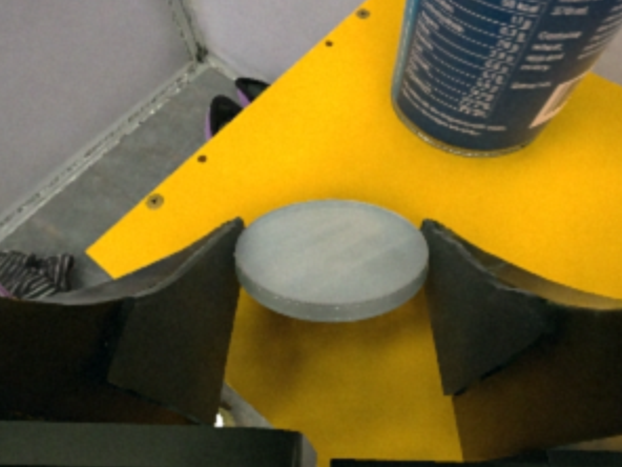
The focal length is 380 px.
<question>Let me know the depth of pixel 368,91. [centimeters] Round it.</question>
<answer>Its depth is about 21 cm.</answer>
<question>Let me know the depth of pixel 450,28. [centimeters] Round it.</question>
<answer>Its depth is about 14 cm.</answer>
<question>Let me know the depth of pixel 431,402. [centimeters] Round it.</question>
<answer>Its depth is about 14 cm.</answer>
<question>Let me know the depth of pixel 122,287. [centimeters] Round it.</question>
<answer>Its depth is about 9 cm.</answer>
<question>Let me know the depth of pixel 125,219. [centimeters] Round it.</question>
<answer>Its depth is about 18 cm.</answer>
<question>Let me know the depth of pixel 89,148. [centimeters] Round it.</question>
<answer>Its depth is about 69 cm.</answer>
